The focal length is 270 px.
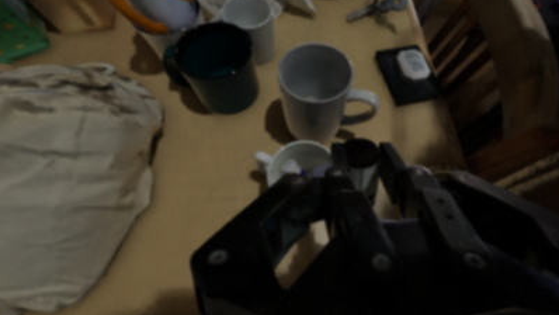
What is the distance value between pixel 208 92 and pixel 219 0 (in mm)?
217

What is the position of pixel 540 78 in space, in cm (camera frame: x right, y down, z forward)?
(34.7, -10.4, 28.4)

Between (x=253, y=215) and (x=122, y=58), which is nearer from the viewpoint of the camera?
(x=253, y=215)

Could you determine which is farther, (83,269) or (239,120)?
(239,120)

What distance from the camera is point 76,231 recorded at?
13.68 inches

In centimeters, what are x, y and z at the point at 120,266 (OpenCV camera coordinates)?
(-17.5, 12.4, 36.9)

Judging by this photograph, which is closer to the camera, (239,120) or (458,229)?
(458,229)

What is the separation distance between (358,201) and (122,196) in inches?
13.65

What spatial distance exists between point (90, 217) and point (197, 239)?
11.6 cm

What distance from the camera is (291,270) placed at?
1.114ft

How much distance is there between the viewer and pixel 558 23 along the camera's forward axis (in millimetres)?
414

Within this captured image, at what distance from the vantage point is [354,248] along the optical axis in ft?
0.251

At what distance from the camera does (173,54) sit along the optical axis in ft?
1.202

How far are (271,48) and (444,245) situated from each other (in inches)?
16.91

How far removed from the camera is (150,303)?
13.74 inches

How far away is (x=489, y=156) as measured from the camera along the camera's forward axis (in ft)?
1.089

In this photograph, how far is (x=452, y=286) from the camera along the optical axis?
0.221ft
